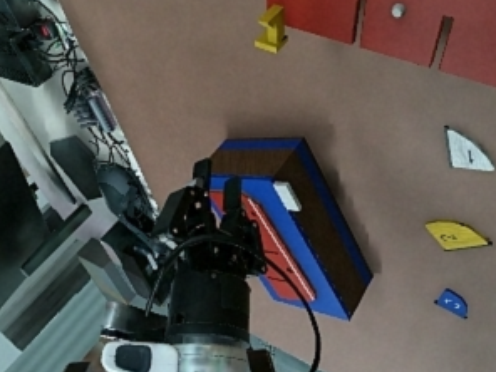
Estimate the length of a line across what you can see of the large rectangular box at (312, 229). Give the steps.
True size: about 35.8 cm
Endpoints: (237, 139), (365, 291)
Size in pixels = sqrt((365 - 237)^2 + (291 - 139)^2) = 199 px
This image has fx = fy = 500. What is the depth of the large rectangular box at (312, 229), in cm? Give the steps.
Depth = focal length * true size / size in pixels = 500 * 35.8 / 199 = 89.9 cm
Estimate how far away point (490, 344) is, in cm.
86.1
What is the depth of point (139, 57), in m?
0.883
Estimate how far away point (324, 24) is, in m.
0.497
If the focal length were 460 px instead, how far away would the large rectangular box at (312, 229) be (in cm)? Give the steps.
Depth = focal length * true size / size in pixels = 460 * 35.8 / 199 = 82.8 cm
